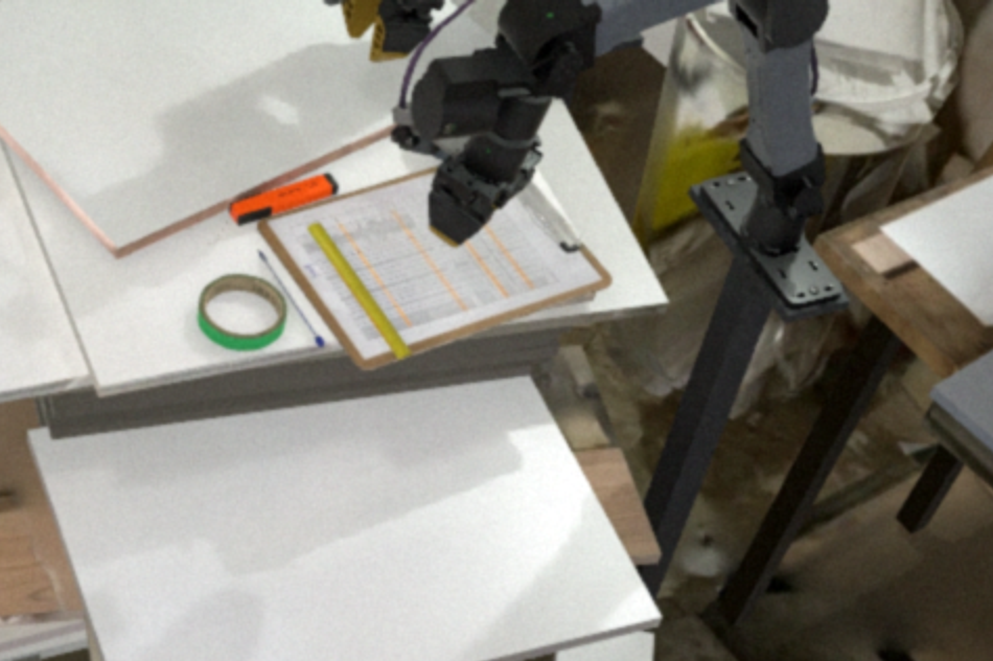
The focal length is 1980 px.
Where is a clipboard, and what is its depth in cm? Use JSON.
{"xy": [437, 279], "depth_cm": 207.8}
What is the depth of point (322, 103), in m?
2.215
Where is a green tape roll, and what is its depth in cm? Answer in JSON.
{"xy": [272, 335], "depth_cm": 197.9}
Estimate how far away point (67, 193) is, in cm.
206.3
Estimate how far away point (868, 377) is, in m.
2.653
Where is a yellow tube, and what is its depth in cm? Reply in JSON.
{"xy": [327, 249], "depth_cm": 207.8}
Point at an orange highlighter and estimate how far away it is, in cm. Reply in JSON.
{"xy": [287, 195], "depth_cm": 211.0}
